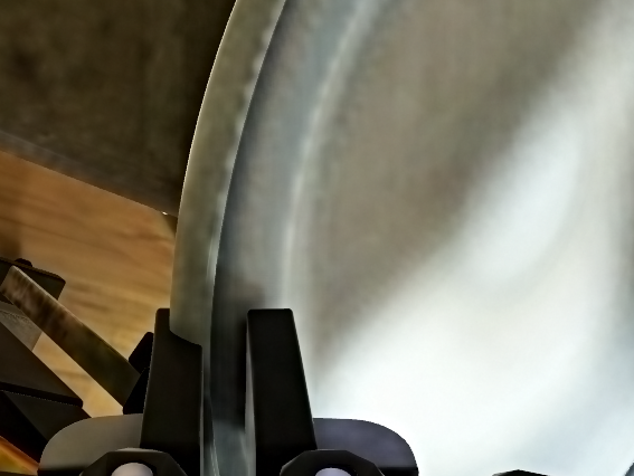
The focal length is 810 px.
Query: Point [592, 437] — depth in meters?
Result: About 0.247 m
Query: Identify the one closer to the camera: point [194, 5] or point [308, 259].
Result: Point [194, 5]
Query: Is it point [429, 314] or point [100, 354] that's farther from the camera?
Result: Point [100, 354]
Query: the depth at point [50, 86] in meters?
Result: About 0.114 m
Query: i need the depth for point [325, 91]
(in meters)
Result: About 0.132 m
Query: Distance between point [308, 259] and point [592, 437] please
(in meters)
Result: About 0.132 m
